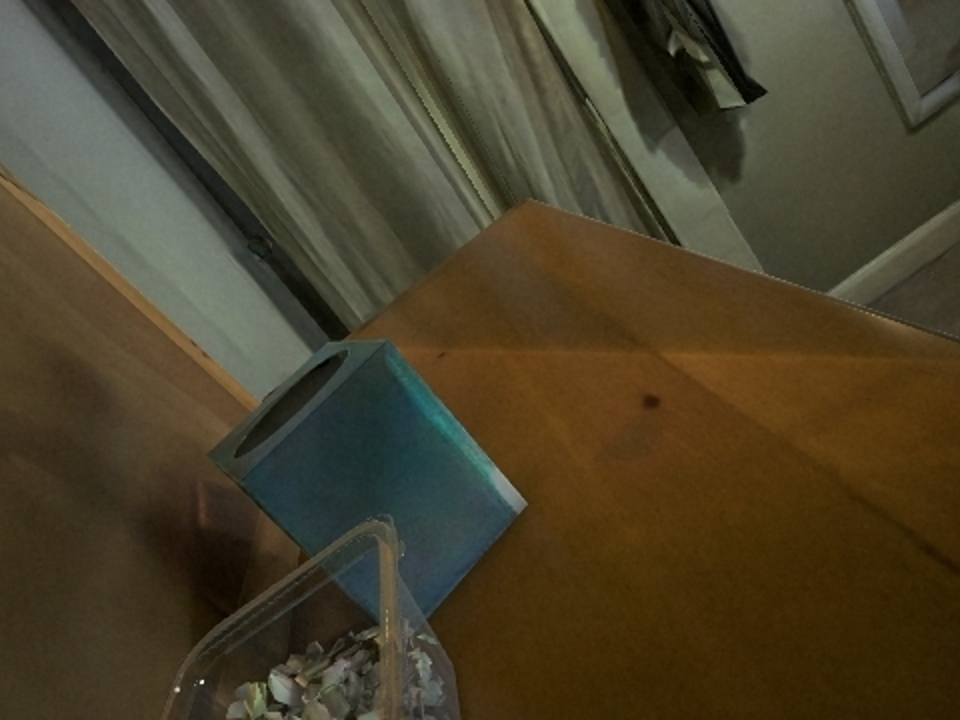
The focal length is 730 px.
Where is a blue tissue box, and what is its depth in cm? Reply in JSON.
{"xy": [391, 423], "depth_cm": 39.2}
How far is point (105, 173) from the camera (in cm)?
116.8
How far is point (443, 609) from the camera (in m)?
0.399
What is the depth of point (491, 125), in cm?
166.0
